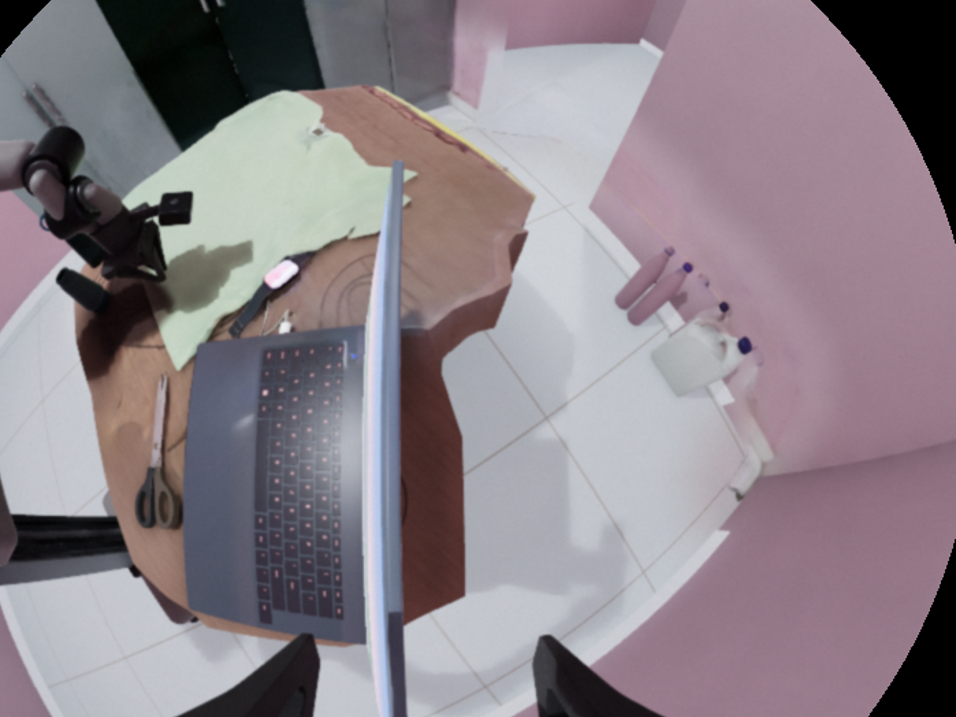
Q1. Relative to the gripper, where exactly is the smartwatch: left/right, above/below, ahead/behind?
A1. The smartwatch is 0.192 m left, 0.129 m up and 0.371 m forward.

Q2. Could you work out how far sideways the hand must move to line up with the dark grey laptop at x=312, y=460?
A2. 0.114 m left, more or less.

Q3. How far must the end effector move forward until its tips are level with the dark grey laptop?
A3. Close to 0.262 m.

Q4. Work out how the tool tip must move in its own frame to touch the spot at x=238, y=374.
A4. Roughly 0.214 m left, 0.027 m up and 0.312 m forward.

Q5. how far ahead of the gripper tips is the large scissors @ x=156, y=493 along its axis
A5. Approximately 0.260 m.

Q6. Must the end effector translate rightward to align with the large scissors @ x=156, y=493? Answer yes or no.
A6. No

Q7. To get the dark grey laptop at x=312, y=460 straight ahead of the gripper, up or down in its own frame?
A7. For pointing at the dark grey laptop at x=312, y=460, the required vertical shift in gripper coordinates is down.

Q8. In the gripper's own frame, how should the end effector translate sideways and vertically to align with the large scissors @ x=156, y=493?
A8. To line the gripper up with the large scissors @ x=156, y=493 in its own frame, it should move 0.333 m left and 0.109 m down.

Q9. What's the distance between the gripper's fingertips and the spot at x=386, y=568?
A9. 0.045 m in a straight line.

